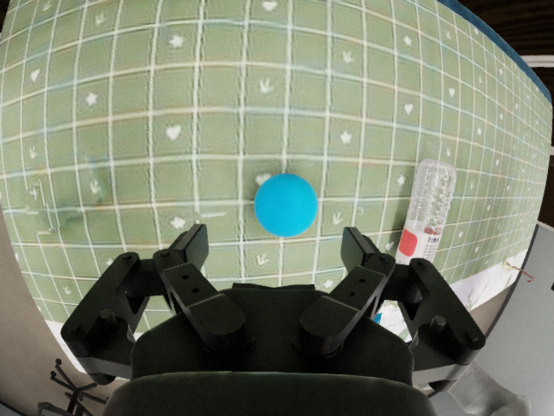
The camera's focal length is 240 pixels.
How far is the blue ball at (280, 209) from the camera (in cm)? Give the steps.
Physical span ≈ 5.9 cm
Opposite edges: (263, 227), (308, 182)
Span in the image = √((308 − 263)² + (227 − 182)²) = 64 px
Depth = focal length × physical span / span in the image = 240 × 5.9 / 64 = 22.1 cm
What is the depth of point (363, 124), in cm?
25.9
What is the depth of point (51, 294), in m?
0.235
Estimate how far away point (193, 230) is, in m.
0.129
